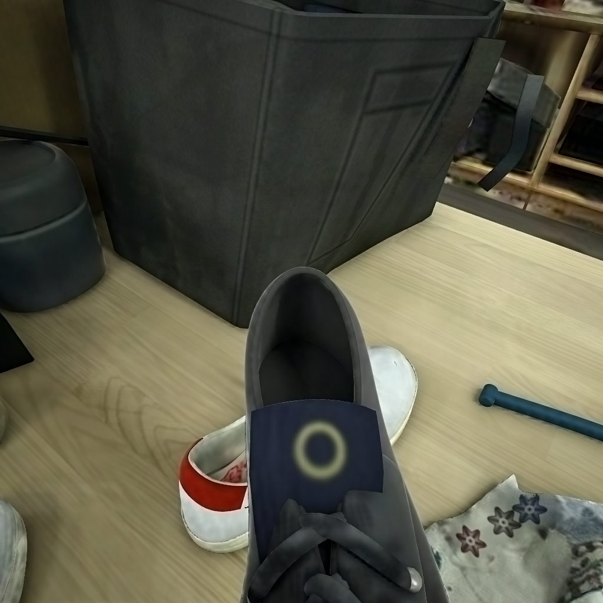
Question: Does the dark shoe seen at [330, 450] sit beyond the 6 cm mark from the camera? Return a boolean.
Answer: true

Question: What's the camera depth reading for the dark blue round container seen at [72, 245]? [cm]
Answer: about 48.1 cm

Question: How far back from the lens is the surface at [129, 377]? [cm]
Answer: about 43.8 cm

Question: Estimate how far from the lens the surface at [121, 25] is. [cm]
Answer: about 37.8 cm

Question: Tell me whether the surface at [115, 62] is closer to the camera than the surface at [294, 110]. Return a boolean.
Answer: false

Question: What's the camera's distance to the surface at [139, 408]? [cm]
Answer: about 41.2 cm

